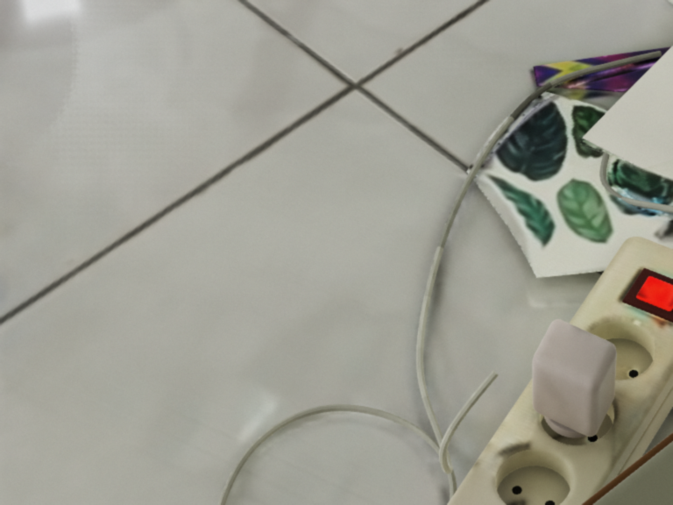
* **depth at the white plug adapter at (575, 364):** 1.1 m.
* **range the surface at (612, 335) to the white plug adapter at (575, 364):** 0.1 m.
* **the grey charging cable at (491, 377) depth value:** 1.1 m.
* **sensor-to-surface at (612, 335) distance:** 1.2 m.
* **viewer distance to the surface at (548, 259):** 1.3 m.
